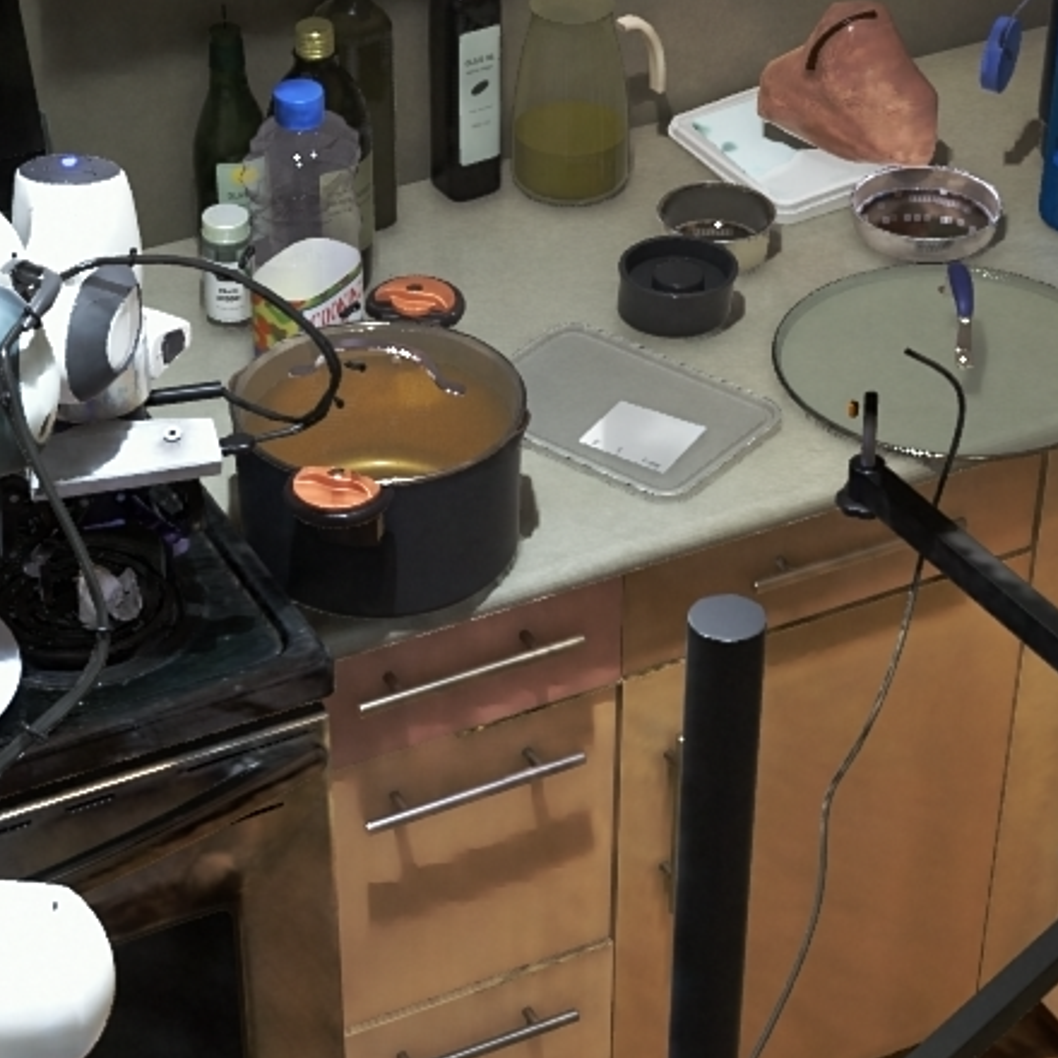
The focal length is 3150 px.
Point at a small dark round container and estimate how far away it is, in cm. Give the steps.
Position in the image: (669, 284)
Endpoints: (618, 287), (733, 287)
Size in pixels = 733 − 618 = 115 px
Actual size ≈ 10.0 cm
Depth = focal length × actual size ÷ size in pixels = 3150 × 10.0 ÷ 115 = 273.9 cm
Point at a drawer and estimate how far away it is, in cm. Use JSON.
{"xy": [494, 828], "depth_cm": 266.6}
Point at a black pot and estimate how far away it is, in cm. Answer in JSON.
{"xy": [450, 554], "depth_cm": 239.7}
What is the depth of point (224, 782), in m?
2.309
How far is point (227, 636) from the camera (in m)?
2.342
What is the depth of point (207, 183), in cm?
277.9
